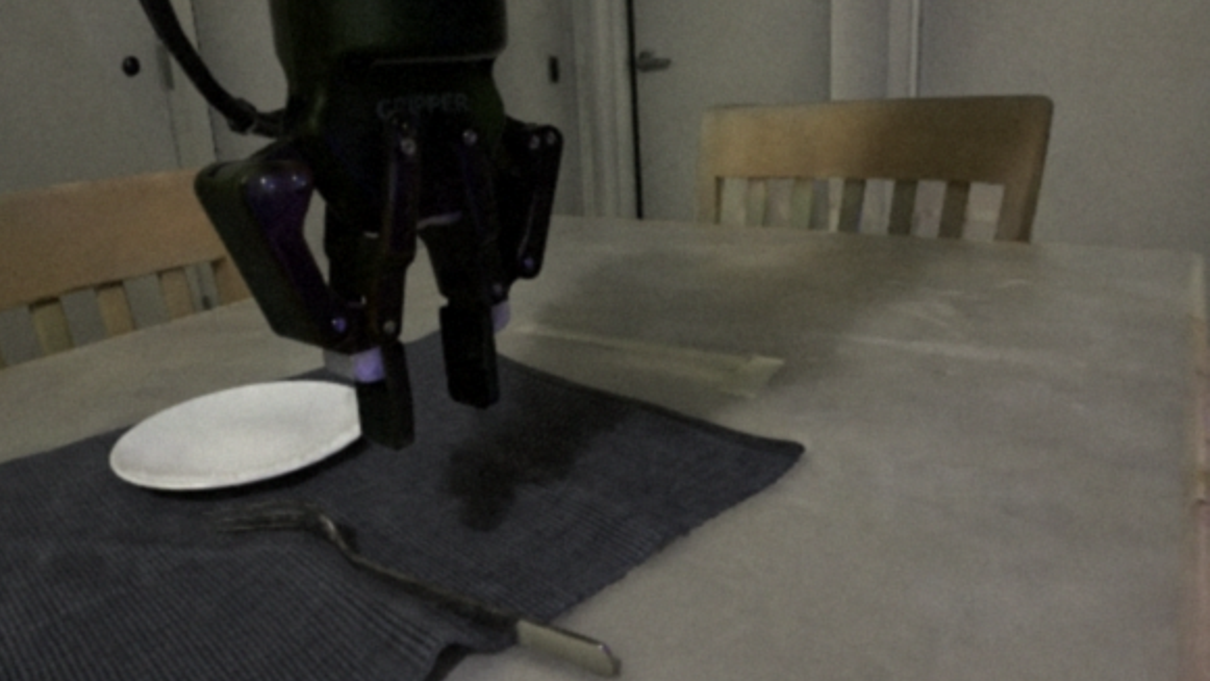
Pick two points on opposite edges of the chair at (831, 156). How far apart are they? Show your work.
True size ≈ 41.1 cm
Edges: (697, 148), (1043, 169)
Size in the image = √((1043 − 697)² + (169 − 148)²) = 347 px
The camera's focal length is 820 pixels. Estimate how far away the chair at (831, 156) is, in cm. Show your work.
Distance from the camera = focal length × true size ÷ size in the image = 820 × 41.1 ÷ 347 = 97.1 cm
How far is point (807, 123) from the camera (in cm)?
105.9
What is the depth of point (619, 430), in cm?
45.5
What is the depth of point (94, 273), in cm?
78.7
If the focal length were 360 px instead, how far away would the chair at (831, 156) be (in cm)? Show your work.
Distance from the camera = focal length × true size ÷ size in the image = 360 × 41.1 ÷ 347 = 42.6 cm
